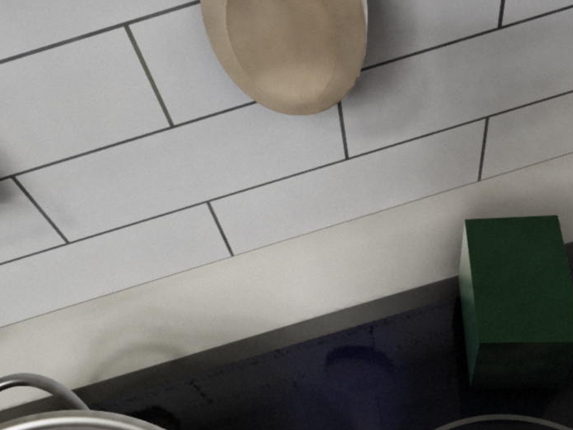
So how far is the green block @ [503, 278] from the surface at [459, 403]? I need it in millimetres. Leave out the unit. 45
Going by depth from the camera, is the surface at [428, 328] the nearer one relative to the green block @ [503, 278]? Write 1 for yes and 0 for no. 0
Find the depth of the surface at [416, 119]. I need it in millimetres. Leave out the unit. 206
How distant is the surface at [465, 114] from the surface at [406, 97]? I need it in millimetres. Leave out the unit. 26
Does the gap between the lens and the surface at [459, 403] exceed 480 millimeters? Write 1 for yes and 0 for no. 0
